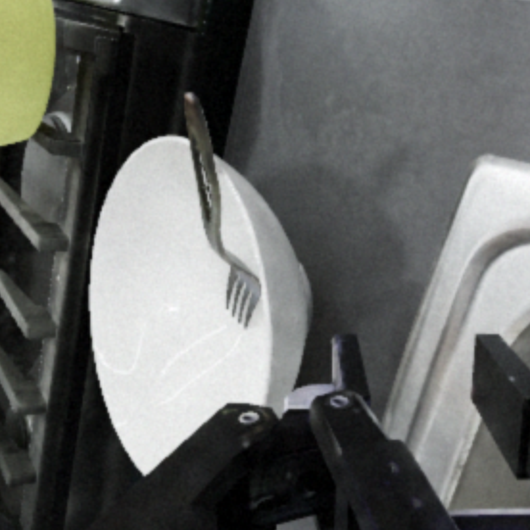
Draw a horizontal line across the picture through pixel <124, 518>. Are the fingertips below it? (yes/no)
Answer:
No
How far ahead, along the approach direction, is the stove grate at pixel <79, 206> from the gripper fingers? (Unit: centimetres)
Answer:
19.0 cm
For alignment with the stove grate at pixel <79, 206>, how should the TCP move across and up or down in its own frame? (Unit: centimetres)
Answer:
Left 16.3 cm / up 1.4 cm
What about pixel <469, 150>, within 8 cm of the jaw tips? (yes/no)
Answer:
No
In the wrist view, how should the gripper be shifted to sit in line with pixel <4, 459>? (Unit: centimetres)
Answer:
Left 23.8 cm / down 16.6 cm
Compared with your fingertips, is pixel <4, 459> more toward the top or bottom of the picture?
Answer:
Bottom
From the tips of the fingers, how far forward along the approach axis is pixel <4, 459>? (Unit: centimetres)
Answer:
20.9 cm
